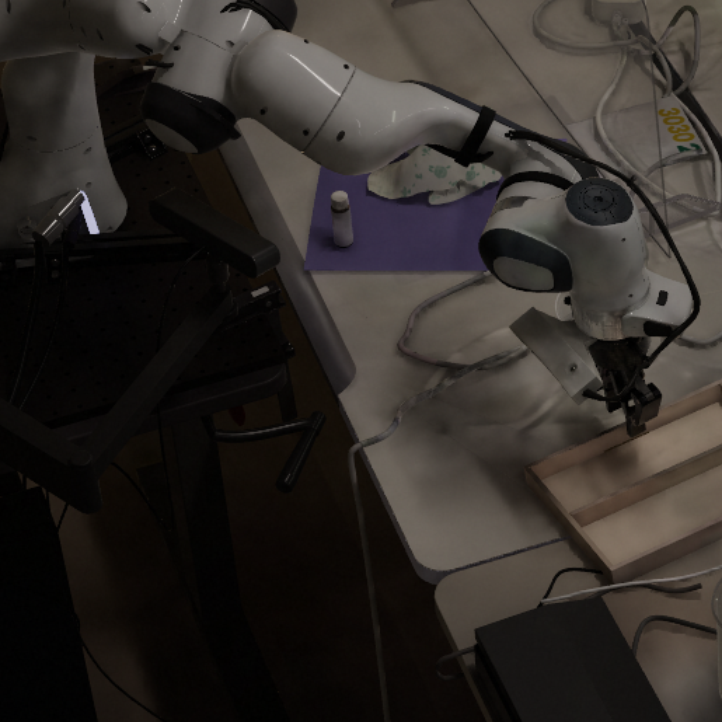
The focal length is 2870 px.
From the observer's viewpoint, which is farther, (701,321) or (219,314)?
(701,321)

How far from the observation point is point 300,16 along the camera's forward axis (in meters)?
3.966

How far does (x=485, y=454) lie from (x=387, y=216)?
0.446 m

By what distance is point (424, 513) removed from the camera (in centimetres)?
325.6

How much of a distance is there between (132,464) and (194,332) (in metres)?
1.218

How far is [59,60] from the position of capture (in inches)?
133.95

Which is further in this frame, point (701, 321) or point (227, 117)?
point (701, 321)

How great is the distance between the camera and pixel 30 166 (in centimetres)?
347.4

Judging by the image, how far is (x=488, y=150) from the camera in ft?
10.349

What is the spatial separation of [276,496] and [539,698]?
1365mm

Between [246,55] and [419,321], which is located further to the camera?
[419,321]

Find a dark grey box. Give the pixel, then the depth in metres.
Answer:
(569, 704), 2.969 metres

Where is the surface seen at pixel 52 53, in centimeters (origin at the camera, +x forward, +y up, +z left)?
(330.7, 35.4, 35.6)

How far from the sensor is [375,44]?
3907 millimetres

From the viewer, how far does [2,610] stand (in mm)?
3673

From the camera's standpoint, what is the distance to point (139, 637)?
4.115 metres

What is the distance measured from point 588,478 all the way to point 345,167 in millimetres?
484

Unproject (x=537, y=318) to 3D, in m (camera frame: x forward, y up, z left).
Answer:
(3.172, 0.047, -0.195)

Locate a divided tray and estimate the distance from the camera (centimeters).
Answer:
(649, 488), 323.9 centimeters
